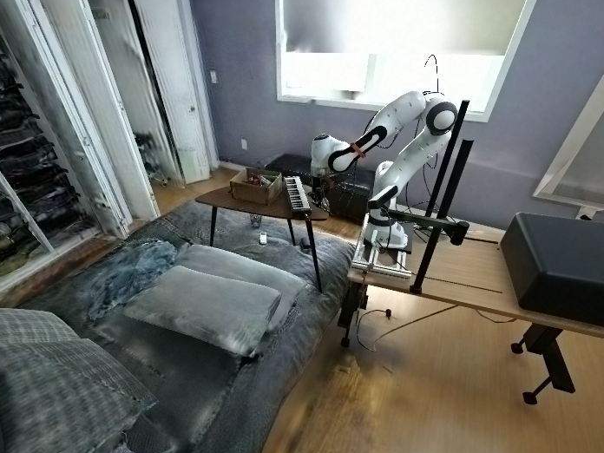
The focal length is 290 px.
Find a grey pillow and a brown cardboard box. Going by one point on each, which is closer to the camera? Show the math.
Grey pillow: at (168, 298), depth: about 140.1 cm
Brown cardboard box: at (274, 190), depth: about 159.0 cm
Depths: 140.1 < 159.0
Closer: grey pillow
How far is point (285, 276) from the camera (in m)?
1.59
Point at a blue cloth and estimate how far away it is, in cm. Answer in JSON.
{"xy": [105, 290], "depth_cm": 174.0}
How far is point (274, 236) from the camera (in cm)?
216.8
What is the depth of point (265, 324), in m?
1.26
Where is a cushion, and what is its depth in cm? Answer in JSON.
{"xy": [68, 418], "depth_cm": 90.8}
